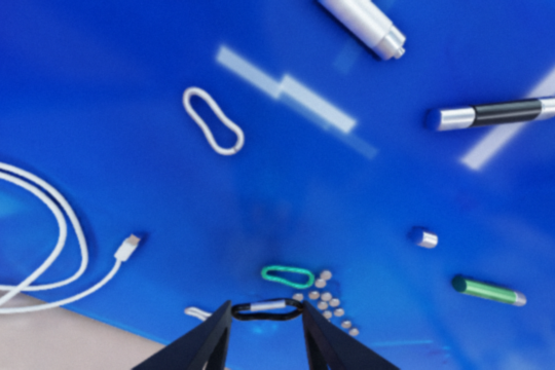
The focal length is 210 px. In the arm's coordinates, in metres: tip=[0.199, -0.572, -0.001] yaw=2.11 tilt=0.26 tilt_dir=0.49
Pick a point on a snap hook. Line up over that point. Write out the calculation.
Snap hook: at (221, 151)
Going straight down, the gripper lands at: (268, 261)
Gap right in the image ≈ -0.029 m
Gap up in the image ≈ 0.093 m
Image right, in the arm's axes = (cos(yaw), sin(yaw)) = (cos(2.11), sin(2.11)) = (-0.513, 0.858)
Image up, in the arm's axes = (-sin(yaw), cos(yaw)) = (-0.858, -0.513)
Move = gap right * image right + gap up * image up = -0.029 * (-0.513, 0.858) + 0.093 * (-0.858, -0.513) = (-0.065, -0.073) m
Goal = tip + move = (0.199, -0.572) + (-0.065, -0.073) = (0.134, -0.645) m
Length of the move = sqrt((-0.065)^2 + (-0.073)^2) = 0.098 m
Already lined up (within 0.02 m)? 0.098 >= 0.02, so no
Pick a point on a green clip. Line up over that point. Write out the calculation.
Green clip: at (312, 278)
Going straight down, the gripper lands at: (268, 261)
Gap right in the image ≈ 0.037 m
Gap up in the image ≈ -0.013 m
Image right, in the arm's axes = (cos(yaw), sin(yaw)) = (cos(2.11), sin(2.11)) = (-0.513, 0.858)
Image up, in the arm's axes = (-sin(yaw), cos(yaw)) = (-0.858, -0.513)
Move = gap right * image right + gap up * image up = 0.037 * (-0.513, 0.858) + (-0.013) * (-0.858, -0.513) = (-0.008, 0.038) m
Goal = tip + move = (0.199, -0.572) + (-0.008, 0.038) = (0.191, -0.534) m
Length of the move = sqrt((-0.008)^2 + 0.038^2) = 0.039 m
Already lined up (within 0.02 m)? 0.039 >= 0.02, so no
